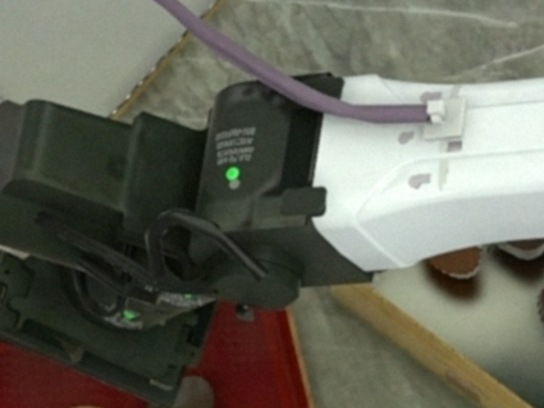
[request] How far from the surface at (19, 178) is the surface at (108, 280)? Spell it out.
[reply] six centimetres
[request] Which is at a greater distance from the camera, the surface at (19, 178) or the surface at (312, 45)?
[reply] the surface at (312, 45)
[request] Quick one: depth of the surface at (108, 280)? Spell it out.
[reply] one hundred twenty-two centimetres
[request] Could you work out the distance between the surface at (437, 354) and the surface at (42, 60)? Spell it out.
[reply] twenty-eight centimetres
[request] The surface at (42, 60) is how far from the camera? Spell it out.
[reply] one hundred sixty-two centimetres
